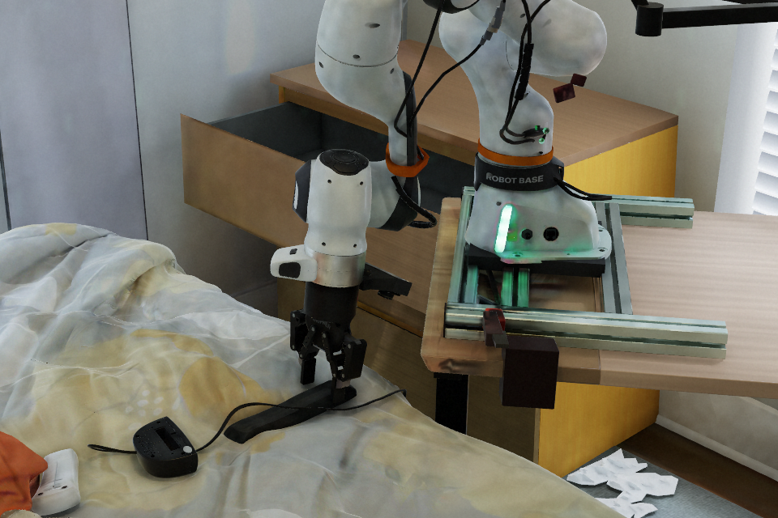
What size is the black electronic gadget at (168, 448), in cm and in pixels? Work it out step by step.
Real size ≈ 7.1 cm
Edges: (140, 463), (188, 439)
Size in pixels = √((188 - 140)² + (463 - 439)²) = 54 px
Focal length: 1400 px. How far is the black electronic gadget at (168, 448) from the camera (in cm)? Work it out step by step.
Distance = focal length × real size / size in pixels = 1400 × 7.1 / 54 = 184.1 cm
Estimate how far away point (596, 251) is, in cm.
214.1
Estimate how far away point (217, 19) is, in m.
3.289
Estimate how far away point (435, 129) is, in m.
2.952
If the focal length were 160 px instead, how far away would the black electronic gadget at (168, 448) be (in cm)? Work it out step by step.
Distance = focal length × real size / size in pixels = 160 × 7.1 / 54 = 21.0 cm
